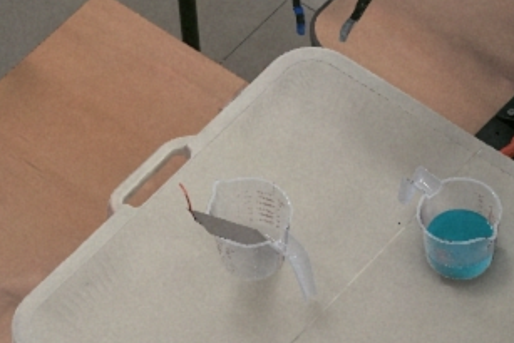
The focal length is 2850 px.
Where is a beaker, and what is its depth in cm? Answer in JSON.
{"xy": [462, 215], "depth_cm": 317.1}
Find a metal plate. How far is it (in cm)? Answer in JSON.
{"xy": [226, 233], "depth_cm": 311.1}
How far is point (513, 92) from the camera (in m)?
3.578
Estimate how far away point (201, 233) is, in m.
3.218
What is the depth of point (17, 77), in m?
3.659
